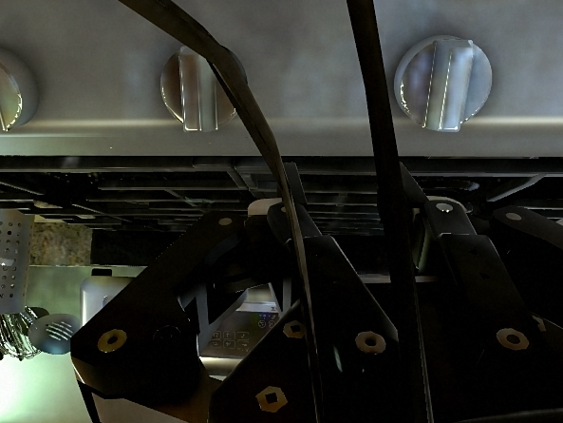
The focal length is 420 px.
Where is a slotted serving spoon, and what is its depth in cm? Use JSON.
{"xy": [41, 340], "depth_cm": 76.3}
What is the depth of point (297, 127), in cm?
24.4
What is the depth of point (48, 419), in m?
0.92
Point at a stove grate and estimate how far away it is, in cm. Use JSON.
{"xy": [120, 164], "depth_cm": 31.9}
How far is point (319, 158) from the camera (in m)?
0.30
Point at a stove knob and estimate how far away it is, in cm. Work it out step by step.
Position in the image: (423, 91)
Edges: (410, 48), (475, 113)
Apparent size = √((475 − 410)² + (113 − 48)²) = 92 px
Physical size ≈ 4.7 cm
Distance = focal length × physical size / apparent size = 420 × 4.7 / 92 = 21.5 cm
